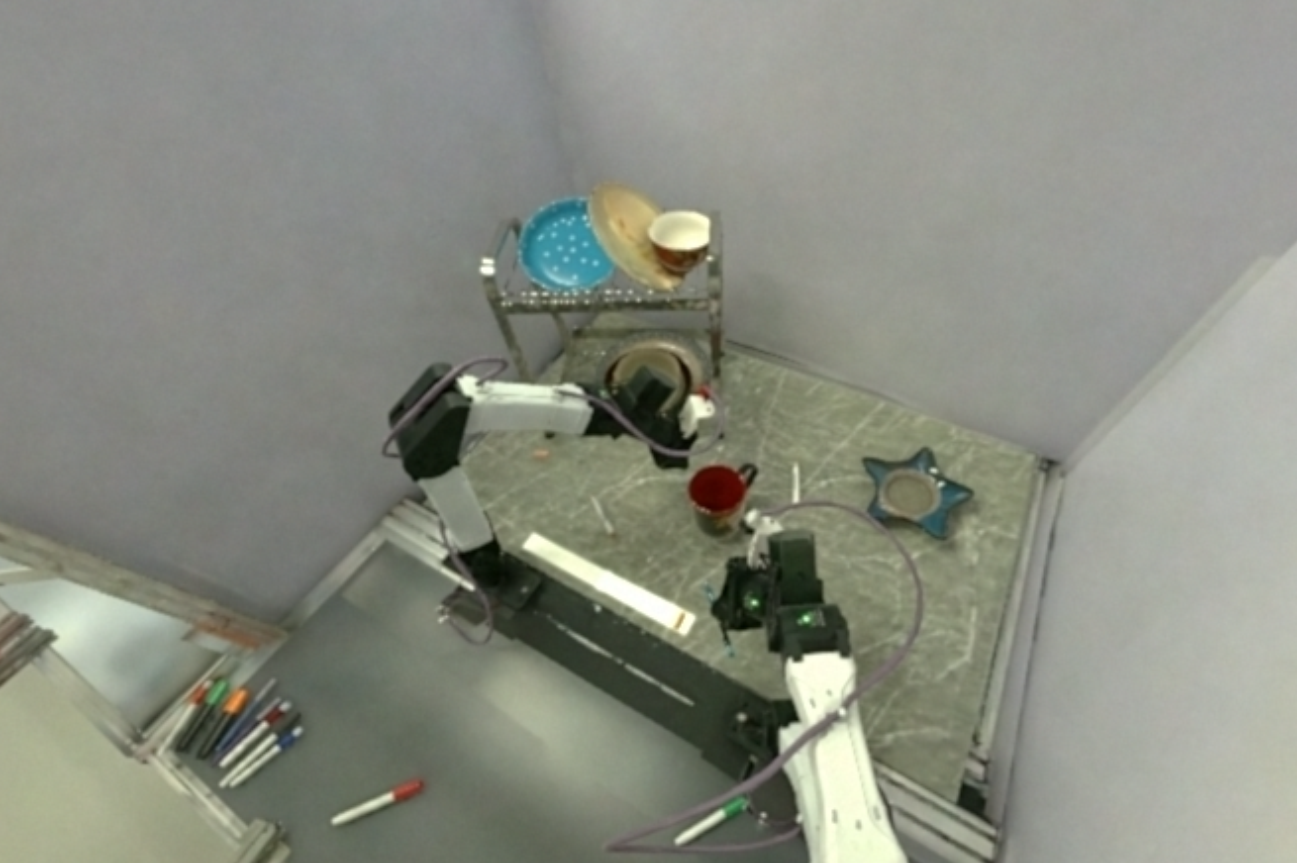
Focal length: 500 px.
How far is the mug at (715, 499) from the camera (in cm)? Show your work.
Real size: about 13.7 cm
Edge pixels: (704, 534), (727, 465)
Size in pixels = sqrt((727 - 704)^2 + (534 - 465)^2) = 73 px
Depth = focal length * real size / size in pixels = 500 * 13.7 / 73 = 93.8 cm
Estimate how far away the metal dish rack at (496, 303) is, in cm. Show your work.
Real size: about 39.3 cm
Edge pixels: (493, 311), (722, 306)
Size in pixels = sqrt((722 - 493)^2 + (311 - 306)^2) = 229 px
Depth = focal length * real size / size in pixels = 500 * 39.3 / 229 = 85.8 cm
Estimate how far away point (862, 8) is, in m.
0.682
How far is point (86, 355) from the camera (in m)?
0.584
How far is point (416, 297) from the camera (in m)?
0.926
